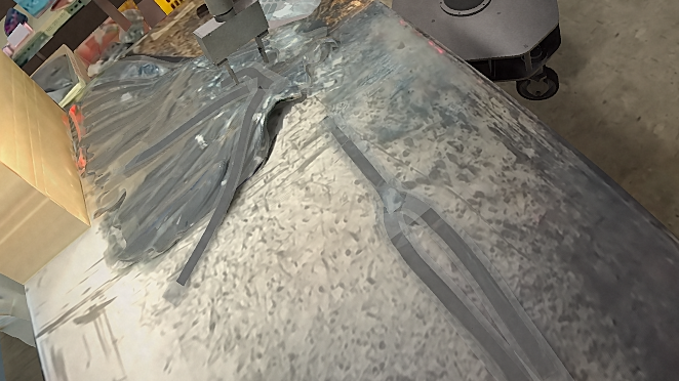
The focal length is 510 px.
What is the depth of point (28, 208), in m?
1.084
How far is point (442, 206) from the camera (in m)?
0.881
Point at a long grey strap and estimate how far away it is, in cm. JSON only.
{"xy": [256, 75], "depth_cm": 118.9}
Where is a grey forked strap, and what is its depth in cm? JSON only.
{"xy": [522, 369], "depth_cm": 66.0}
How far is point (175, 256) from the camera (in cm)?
106.7
